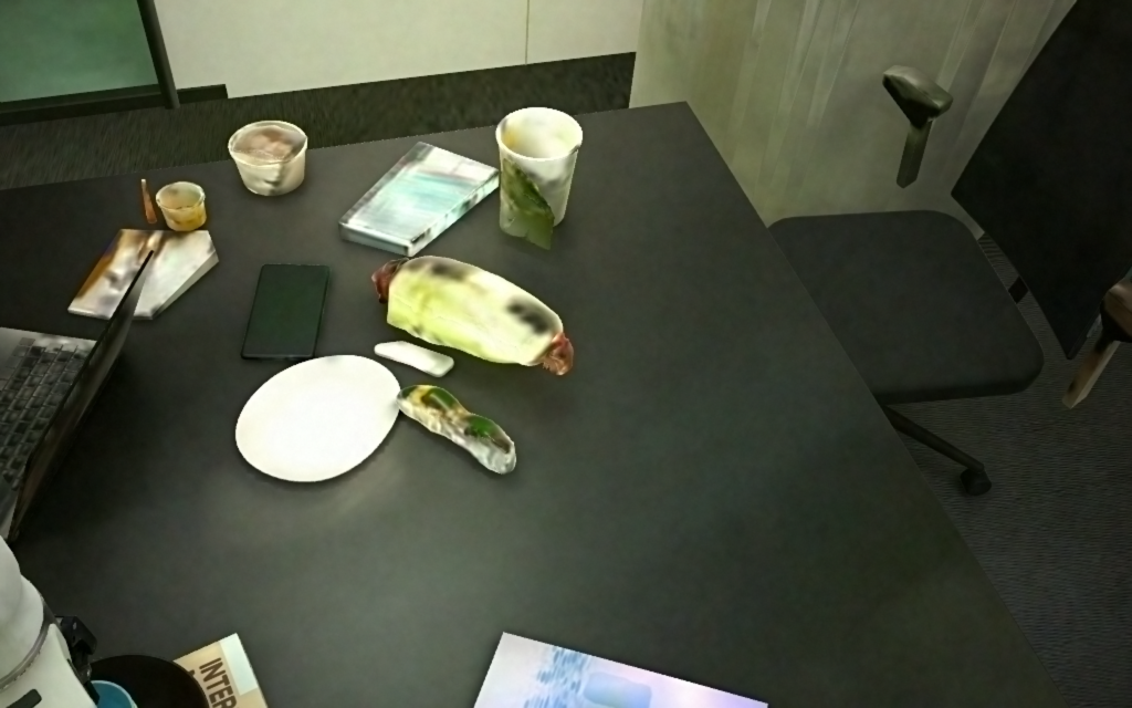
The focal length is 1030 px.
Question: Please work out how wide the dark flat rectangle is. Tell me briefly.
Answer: Maybe 0.1 m.

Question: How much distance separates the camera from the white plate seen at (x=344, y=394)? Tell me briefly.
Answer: Approximately 1.3 m.

